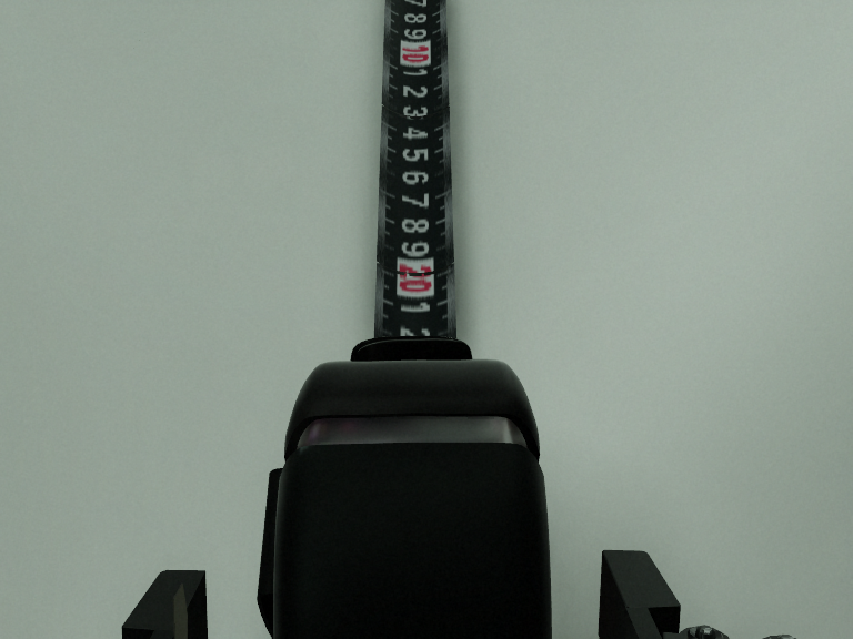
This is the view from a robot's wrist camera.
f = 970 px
Fingertips to the point at 806,477, what's the distance?
Answer:
about 0.130m
Tool tip moves 0.052m along its heading. Still short of the point at 666,527 afterwards?
Answer:
yes
Check whether the end effector's approach axis comes within 0.03m of the point at 666,527.
Answer:
no
Robot, how far forward along the gripper's pointing direction is the point at 708,492 from your fingertips?
Answer:
about 0.082m
Is the point at 708,492 right of the gripper or left of it?
Answer:
right
